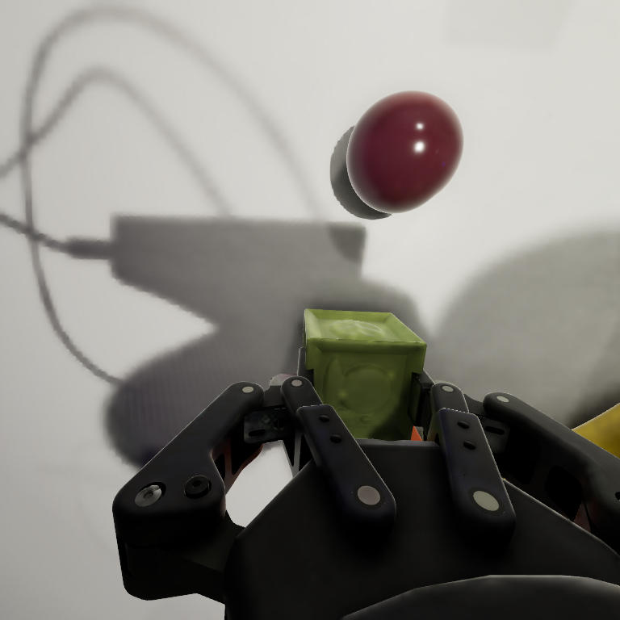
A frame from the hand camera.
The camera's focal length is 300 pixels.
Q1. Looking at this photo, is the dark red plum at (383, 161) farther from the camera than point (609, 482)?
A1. Yes.

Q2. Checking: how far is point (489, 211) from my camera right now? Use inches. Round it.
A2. 7

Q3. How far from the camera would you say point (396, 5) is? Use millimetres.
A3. 153

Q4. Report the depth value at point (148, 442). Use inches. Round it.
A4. 9

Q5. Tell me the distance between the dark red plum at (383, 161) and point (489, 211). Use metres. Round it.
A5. 0.09

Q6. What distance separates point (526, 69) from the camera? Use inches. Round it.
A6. 6

